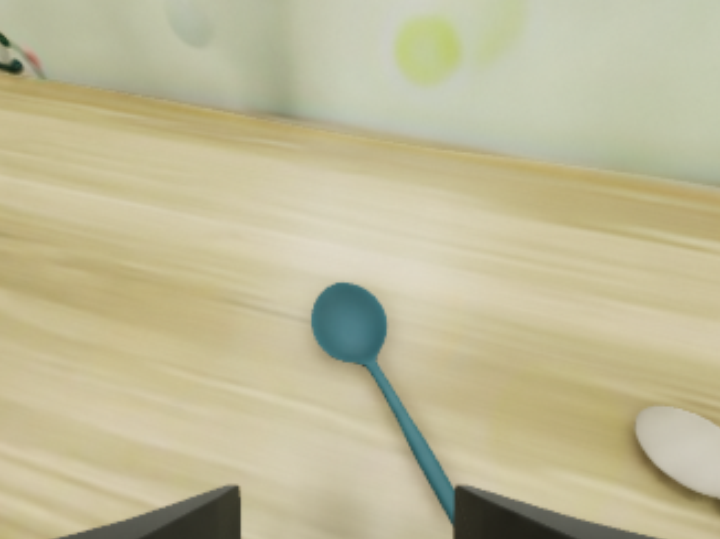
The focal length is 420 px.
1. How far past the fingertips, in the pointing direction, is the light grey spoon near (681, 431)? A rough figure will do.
0.10 meters
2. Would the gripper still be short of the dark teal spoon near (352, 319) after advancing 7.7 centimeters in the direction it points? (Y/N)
Y
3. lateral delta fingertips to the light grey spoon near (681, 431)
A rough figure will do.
right by 0.15 meters
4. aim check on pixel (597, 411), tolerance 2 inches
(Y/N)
N
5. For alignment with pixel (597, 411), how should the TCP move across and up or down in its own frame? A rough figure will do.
right by 0.13 meters / down by 0.02 meters
